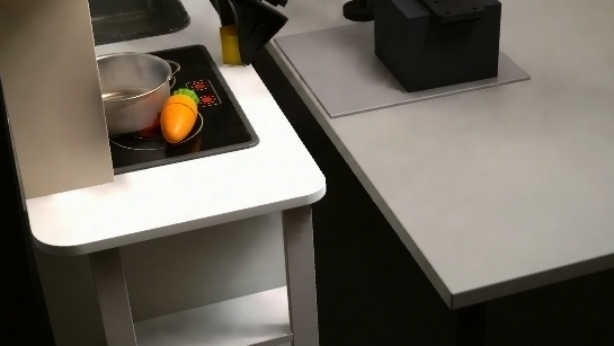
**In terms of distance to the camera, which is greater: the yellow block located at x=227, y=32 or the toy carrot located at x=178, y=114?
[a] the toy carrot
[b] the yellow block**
b

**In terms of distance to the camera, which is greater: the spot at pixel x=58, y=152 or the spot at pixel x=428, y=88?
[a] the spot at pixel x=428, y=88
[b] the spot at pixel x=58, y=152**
a

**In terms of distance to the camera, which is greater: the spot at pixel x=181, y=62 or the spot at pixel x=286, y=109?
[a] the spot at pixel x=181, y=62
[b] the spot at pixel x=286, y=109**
b

